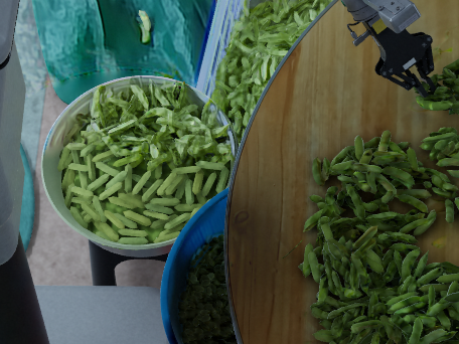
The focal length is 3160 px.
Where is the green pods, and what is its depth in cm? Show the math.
Location: (155, 185)
Endpoints: (61, 179), (229, 145)
Span in the image = sqrt((229 - 61)^2 + (179 - 145)^2) = 171 px
Real span: about 27.3 cm
Distance = focal length * real span / span in the image = 3160 * 27.3 / 171 = 504.5 cm
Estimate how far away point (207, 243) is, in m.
4.655
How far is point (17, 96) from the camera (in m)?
4.159
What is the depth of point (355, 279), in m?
4.348
